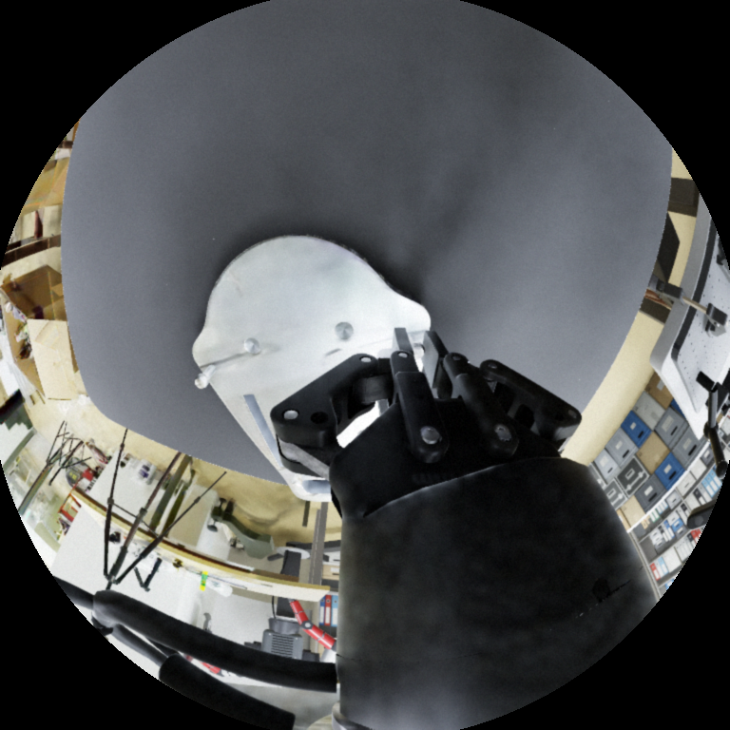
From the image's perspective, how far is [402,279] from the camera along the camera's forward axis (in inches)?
7.04

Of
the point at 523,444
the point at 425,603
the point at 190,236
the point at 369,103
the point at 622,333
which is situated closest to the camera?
the point at 425,603

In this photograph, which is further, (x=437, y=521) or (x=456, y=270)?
(x=456, y=270)

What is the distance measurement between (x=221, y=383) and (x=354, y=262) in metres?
0.15

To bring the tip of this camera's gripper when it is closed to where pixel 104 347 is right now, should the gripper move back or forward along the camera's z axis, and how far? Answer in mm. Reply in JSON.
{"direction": "forward", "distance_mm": 25}

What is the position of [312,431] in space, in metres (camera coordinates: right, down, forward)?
(-0.017, 0.021, 0.079)

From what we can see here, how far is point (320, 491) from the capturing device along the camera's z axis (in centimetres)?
27.5

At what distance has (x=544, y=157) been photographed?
12.3 cm

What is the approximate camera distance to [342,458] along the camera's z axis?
0.07 metres

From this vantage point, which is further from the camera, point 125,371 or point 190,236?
point 125,371

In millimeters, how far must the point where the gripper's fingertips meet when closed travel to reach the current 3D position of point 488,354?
85

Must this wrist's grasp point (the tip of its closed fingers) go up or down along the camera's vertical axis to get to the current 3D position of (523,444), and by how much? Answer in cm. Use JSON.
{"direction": "down", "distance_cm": 4.3}

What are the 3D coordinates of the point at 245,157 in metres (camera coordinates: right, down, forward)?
(-0.084, -0.147, 0.128)

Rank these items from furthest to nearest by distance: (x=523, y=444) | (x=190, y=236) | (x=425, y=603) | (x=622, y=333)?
(x=622, y=333)
(x=190, y=236)
(x=523, y=444)
(x=425, y=603)

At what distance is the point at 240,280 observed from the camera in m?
0.16

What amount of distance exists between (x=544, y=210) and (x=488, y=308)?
99mm

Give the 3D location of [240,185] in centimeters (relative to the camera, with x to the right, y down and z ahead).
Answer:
(-8.9, -12.7, 13.9)

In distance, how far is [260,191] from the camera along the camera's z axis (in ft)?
0.47

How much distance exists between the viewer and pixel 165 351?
20.1cm

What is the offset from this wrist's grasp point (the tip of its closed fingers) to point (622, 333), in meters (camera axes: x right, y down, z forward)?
(0.272, -0.023, 0.028)

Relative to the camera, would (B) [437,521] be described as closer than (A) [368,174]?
Yes

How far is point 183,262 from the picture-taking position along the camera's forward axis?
16.3 cm

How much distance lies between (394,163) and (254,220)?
105 mm

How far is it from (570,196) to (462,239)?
118 mm

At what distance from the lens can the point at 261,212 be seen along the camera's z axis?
151 millimetres

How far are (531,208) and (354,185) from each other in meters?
0.14

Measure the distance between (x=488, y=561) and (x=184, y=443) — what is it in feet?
1.15
